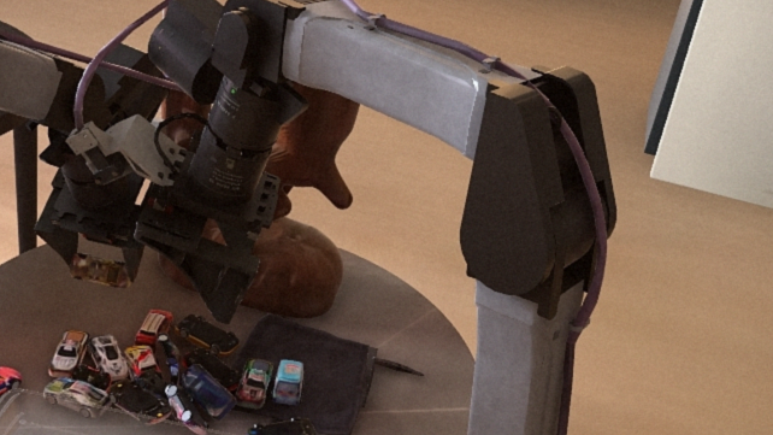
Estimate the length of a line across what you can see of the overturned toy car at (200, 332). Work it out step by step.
Real span: about 7.1 cm
Opposite edges: (179, 321), (234, 349)
Span in the image = sqrt((234 - 179)^2 + (349 - 321)^2) = 62 px
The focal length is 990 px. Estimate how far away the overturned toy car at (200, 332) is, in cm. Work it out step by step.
Distance from the camera = focal length * real span / span in the image = 990 * 7.1 / 62 = 113.4 cm
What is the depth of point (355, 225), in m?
2.200
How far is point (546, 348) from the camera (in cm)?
63.7
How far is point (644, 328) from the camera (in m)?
2.001
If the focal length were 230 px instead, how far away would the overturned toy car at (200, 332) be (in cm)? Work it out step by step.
Distance from the camera = focal length * real span / span in the image = 230 * 7.1 / 62 = 26.3 cm
